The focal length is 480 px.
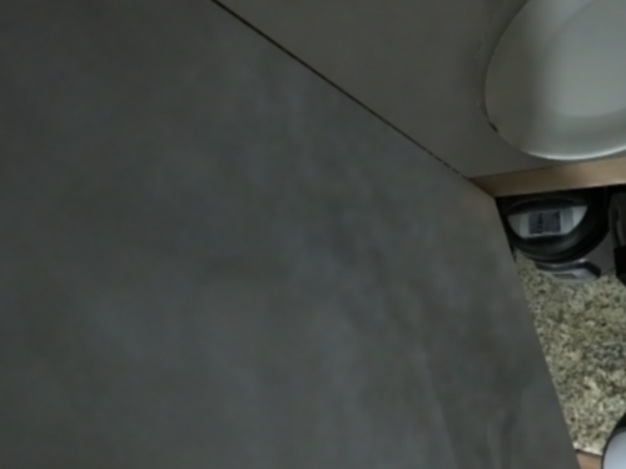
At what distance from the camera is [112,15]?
0.292m

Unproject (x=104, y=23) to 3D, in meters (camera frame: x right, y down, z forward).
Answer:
(-0.116, -0.120, 0.286)

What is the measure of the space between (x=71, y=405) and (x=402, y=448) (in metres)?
0.190

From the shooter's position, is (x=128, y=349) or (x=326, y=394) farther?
(x=326, y=394)

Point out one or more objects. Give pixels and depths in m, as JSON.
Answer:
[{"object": "dinner plate", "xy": [561, 105], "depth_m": 0.459}]

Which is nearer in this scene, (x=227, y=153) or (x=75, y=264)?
(x=75, y=264)

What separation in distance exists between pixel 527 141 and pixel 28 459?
44.9 centimetres

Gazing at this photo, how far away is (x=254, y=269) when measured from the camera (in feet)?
0.922

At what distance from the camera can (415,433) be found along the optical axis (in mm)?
311

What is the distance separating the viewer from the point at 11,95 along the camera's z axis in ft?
0.757

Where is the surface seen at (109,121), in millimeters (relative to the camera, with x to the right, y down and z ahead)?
(-101, -58, 259)

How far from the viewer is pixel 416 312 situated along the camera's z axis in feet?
1.225

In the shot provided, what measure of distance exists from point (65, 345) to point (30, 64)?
0.135 m

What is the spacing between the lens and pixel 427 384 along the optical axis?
0.343m

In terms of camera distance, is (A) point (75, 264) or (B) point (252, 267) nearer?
(A) point (75, 264)

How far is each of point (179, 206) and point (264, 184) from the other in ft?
0.223

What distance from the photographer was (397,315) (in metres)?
0.354

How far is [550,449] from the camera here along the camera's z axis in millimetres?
425
